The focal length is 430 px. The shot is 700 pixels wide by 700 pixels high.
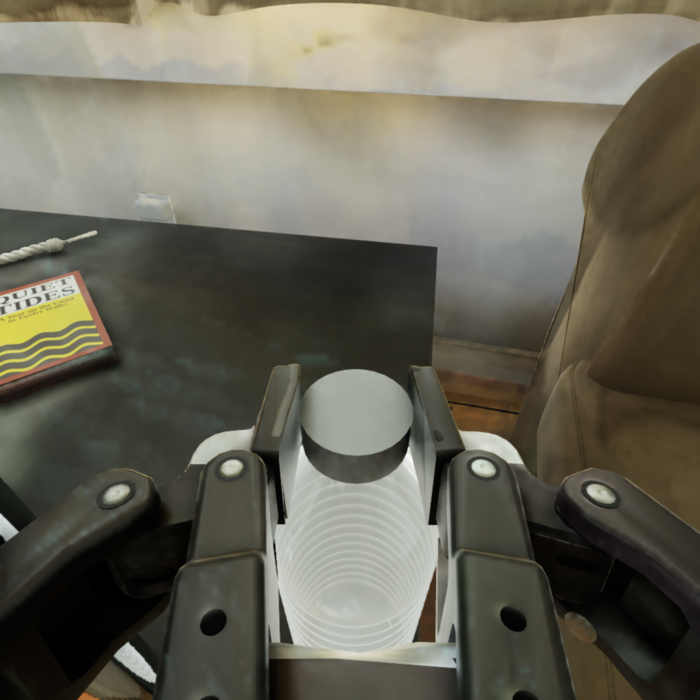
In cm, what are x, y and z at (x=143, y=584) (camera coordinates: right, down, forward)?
(-3.7, 4.2, 7.7)

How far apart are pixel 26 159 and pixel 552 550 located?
121.8cm

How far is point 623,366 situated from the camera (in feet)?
1.320

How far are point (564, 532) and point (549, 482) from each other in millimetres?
378

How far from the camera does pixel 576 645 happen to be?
27.8 cm

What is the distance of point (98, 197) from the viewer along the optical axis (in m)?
0.950

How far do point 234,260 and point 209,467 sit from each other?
557mm

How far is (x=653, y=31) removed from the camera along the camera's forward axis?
529 millimetres

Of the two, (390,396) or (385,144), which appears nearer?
(390,396)

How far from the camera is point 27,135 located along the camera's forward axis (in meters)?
0.896

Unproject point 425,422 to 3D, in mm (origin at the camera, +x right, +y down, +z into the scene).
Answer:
(17, 17, 99)

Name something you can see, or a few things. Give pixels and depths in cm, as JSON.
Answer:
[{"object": "cord", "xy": [46, 246], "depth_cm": 59.8}, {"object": "yellow book", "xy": [53, 315], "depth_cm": 46.3}]

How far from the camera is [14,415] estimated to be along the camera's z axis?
0.384 metres

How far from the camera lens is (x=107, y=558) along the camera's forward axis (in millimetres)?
75

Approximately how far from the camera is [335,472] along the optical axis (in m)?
0.107

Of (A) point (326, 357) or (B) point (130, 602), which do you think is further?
(A) point (326, 357)

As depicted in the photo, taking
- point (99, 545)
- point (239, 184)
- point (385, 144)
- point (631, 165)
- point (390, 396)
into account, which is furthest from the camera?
point (239, 184)

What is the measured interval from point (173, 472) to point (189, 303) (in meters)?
0.242
